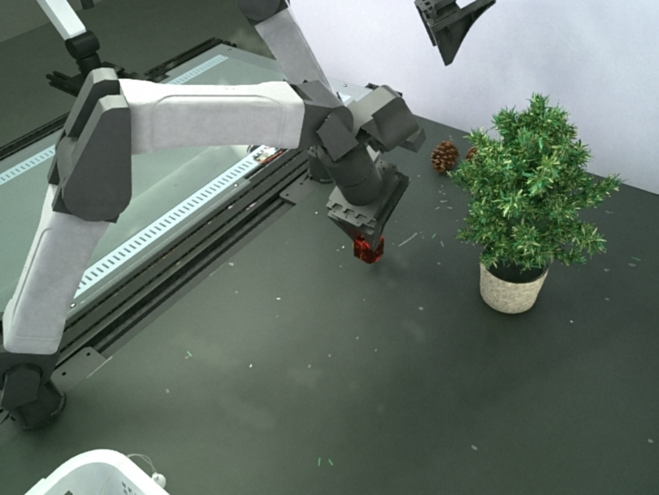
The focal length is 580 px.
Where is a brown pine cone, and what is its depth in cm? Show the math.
Pixel: (446, 161)
Opposite edges: (435, 169), (453, 144)
Size in the image = sqrt((453 - 435)**2 + (169 - 144)**2) = 31 px
Real size ~ 5.5 cm
Distance from the camera = focal length * real size / size in the image = 580 * 5.5 / 31 = 102.9 cm
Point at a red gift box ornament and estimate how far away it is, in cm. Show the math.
Pixel: (371, 258)
Opposite edges: (352, 247), (383, 251)
Size in the image = sqrt((383 - 352)**2 + (251 - 247)**2) = 31 px
Real size ~ 4.7 cm
Distance from the camera = focal length * real size / size in the image = 580 * 4.7 / 31 = 87.9 cm
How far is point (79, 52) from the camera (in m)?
1.362
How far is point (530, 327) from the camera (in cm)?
79.6
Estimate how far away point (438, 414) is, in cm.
71.0
